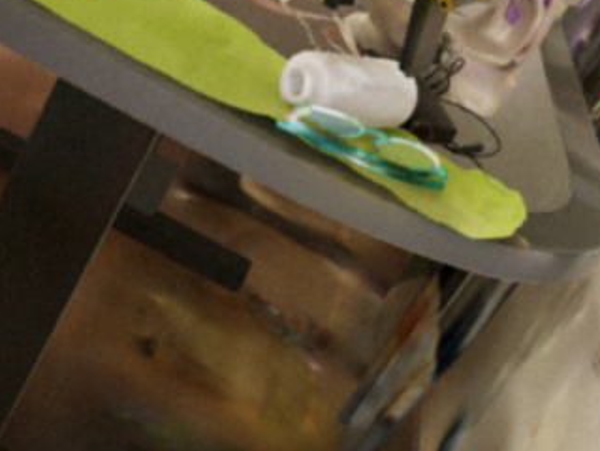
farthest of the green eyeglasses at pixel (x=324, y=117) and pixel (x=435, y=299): Pixel (x=435, y=299).
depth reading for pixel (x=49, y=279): 1.36 meters.
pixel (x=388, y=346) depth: 1.86 meters.
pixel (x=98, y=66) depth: 0.83 meters.
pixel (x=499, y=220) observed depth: 0.89 meters.
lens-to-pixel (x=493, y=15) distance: 1.11 meters.
